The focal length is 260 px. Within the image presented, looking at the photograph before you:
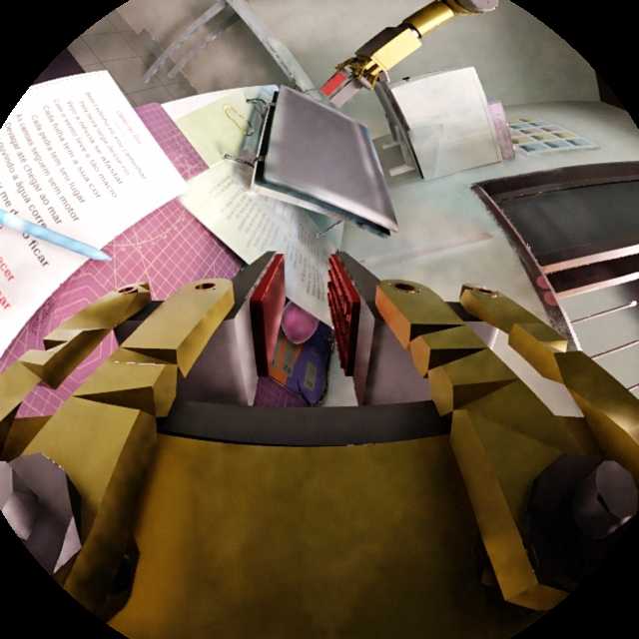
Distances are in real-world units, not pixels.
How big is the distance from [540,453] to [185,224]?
0.28 meters

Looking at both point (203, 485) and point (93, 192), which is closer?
point (203, 485)

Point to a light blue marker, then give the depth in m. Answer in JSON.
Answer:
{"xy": [95, 253], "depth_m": 0.129}

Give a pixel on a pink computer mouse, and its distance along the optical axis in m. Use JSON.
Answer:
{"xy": [295, 323], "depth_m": 0.324}

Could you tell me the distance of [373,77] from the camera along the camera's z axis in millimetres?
286

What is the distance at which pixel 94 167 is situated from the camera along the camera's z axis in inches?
5.08

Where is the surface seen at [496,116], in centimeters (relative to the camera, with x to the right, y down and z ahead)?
(49.8, -57.1, 43.2)

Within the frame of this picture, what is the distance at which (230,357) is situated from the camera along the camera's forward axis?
0.148ft

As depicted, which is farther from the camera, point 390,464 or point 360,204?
point 360,204

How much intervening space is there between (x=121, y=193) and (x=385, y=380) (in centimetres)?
24.4

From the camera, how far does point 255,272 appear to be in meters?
0.07

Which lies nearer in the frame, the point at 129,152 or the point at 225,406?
the point at 225,406

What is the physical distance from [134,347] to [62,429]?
0.045 ft

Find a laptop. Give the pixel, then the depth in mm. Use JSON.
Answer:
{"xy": [319, 180], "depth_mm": 337}

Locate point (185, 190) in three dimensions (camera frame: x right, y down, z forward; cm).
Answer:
(-14.0, -13.5, 21.8)

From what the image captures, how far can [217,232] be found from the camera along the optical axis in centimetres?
25.4

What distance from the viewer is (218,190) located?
27.1 cm

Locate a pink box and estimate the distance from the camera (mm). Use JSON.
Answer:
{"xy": [508, 154], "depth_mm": 507}

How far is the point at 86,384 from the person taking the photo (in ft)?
0.06

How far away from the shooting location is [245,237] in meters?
0.28

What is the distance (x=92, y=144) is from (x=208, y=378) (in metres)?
0.26
